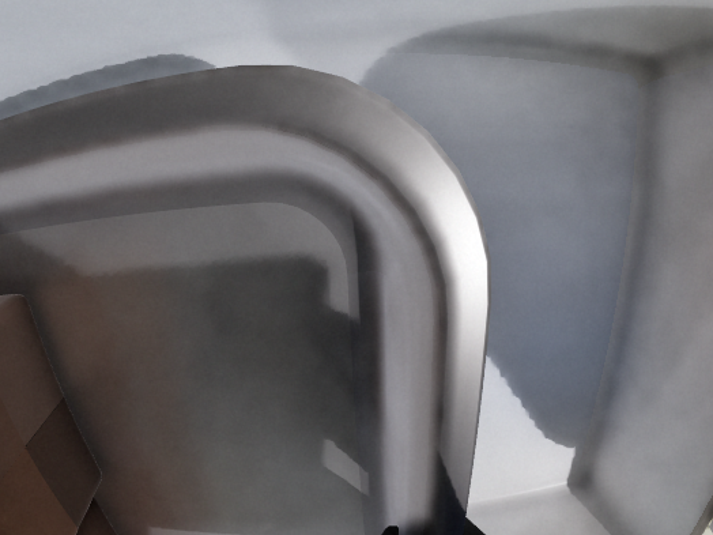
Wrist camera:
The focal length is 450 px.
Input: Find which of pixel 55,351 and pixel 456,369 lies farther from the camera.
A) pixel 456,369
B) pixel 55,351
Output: B
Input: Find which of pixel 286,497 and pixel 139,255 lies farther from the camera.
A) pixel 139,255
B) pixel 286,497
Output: B
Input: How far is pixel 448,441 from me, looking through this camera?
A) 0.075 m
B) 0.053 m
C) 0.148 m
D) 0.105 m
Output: A
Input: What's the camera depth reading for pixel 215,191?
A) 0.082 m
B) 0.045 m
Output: A
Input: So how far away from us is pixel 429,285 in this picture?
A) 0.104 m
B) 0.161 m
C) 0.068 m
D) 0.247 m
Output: C
